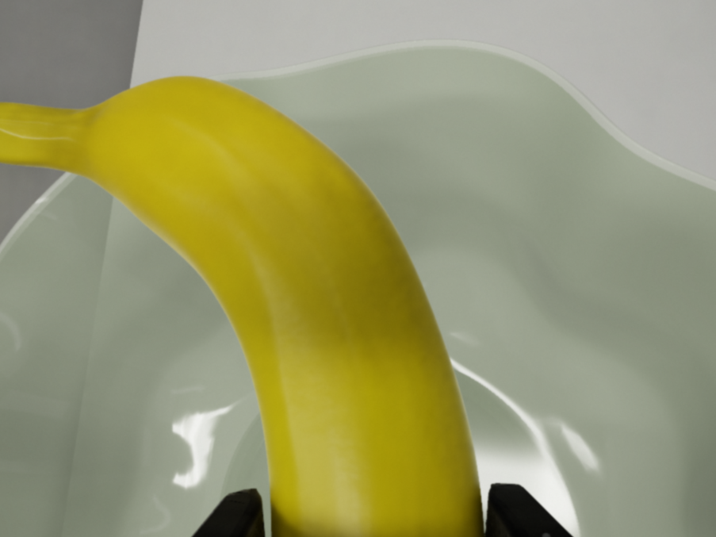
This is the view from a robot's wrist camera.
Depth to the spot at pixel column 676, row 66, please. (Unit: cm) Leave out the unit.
17.4
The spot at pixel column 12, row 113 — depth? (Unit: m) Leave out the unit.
0.135
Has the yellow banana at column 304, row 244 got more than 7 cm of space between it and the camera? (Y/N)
Y
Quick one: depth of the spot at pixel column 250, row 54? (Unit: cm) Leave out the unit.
22.5
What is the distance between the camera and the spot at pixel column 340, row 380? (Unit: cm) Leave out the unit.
10.8
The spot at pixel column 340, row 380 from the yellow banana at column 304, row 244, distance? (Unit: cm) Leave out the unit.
2.2
